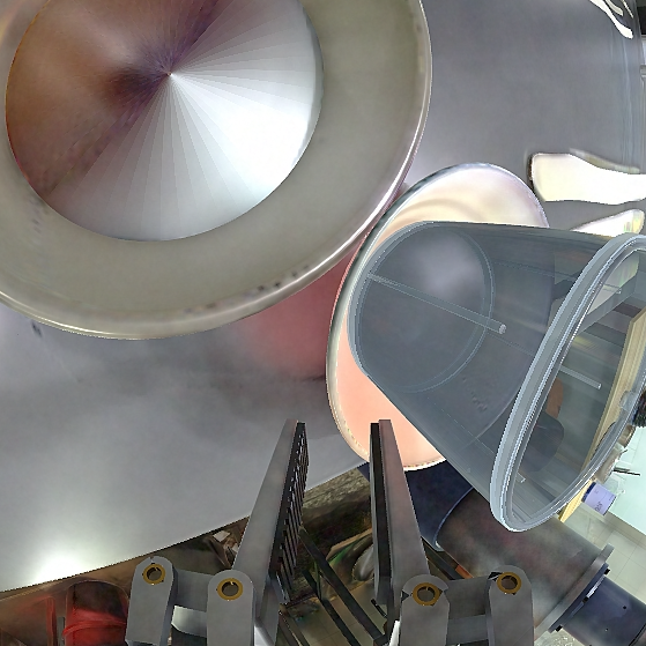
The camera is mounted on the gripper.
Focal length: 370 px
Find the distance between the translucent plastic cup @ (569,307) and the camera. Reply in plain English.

The translucent plastic cup @ (569,307) lies at roughly 10 cm from the camera.

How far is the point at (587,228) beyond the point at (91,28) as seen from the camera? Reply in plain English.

The distance from the camera to the point at (587,228) exceeds that to the point at (91,28) by 30 cm.

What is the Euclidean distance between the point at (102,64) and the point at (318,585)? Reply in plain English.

Measured point to point, the point at (102,64) and the point at (318,585) are 188 cm apart.

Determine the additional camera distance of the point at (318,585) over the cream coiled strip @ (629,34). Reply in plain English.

Along the optical axis, the point at (318,585) is offset behind the cream coiled strip @ (629,34) by 106 cm.

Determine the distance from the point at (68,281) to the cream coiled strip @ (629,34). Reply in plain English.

The distance of the point at (68,281) from the cream coiled strip @ (629,34) is about 89 cm.

